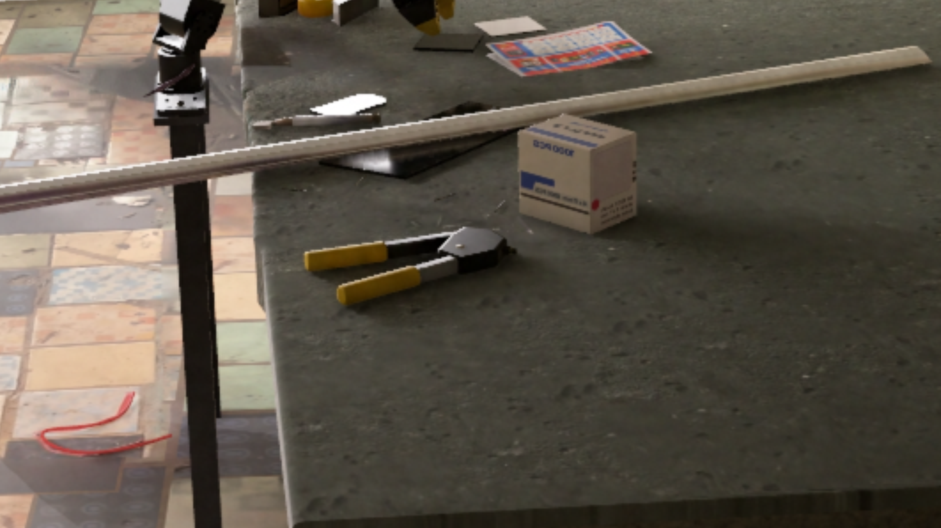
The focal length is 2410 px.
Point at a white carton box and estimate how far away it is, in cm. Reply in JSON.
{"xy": [576, 185], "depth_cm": 290.7}
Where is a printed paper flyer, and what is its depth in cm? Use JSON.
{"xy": [589, 48], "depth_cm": 362.1}
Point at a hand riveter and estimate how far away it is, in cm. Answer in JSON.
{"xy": [461, 254], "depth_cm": 281.1}
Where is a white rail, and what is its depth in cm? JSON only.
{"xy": [7, 197], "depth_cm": 306.1}
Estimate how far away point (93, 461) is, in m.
4.199
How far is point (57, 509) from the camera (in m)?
4.034
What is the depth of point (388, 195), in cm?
307.7
